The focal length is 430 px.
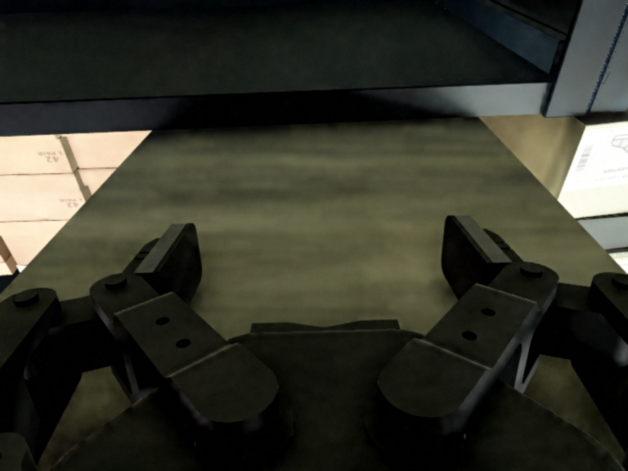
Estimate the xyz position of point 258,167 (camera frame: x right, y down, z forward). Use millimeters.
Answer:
(-31, -38, 239)

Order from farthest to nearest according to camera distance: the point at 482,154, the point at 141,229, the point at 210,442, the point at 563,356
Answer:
the point at 482,154
the point at 141,229
the point at 563,356
the point at 210,442

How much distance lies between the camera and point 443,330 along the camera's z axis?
7.6 centimetres

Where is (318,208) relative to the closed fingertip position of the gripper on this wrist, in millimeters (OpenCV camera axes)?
(0, -13, 44)

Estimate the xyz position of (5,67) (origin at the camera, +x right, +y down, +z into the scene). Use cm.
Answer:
(-25.7, -14.0, 35.8)

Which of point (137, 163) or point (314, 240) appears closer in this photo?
point (314, 240)

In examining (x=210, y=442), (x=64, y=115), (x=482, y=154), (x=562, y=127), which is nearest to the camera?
(x=210, y=442)

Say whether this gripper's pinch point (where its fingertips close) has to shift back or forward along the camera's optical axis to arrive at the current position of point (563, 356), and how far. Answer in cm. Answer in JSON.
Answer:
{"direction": "back", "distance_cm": 5.2}

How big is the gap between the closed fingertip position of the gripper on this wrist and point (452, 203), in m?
0.078

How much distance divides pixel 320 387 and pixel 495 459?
2.8cm

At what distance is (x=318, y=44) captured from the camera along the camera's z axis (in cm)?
39.7

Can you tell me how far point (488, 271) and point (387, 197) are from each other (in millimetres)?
99

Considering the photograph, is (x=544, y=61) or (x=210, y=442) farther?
(x=544, y=61)

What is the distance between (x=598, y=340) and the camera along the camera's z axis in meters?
0.099

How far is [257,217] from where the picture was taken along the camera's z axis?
0.636ft

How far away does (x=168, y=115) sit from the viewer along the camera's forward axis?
284 mm

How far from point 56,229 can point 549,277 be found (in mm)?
1031

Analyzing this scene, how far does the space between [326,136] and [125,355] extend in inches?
8.38

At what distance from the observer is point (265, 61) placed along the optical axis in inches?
14.08

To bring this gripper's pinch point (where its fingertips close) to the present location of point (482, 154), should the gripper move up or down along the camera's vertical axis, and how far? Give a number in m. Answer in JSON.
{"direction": "up", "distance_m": 0.047}

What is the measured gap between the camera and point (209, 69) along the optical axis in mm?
345

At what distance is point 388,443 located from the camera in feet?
0.201

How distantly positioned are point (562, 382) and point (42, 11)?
26.33 inches

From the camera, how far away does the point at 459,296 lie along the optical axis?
0.134 m

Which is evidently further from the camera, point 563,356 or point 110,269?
point 110,269

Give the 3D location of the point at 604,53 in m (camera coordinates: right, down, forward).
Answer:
(0.184, -0.115, 0.273)

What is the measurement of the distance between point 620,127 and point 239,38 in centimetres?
33.0
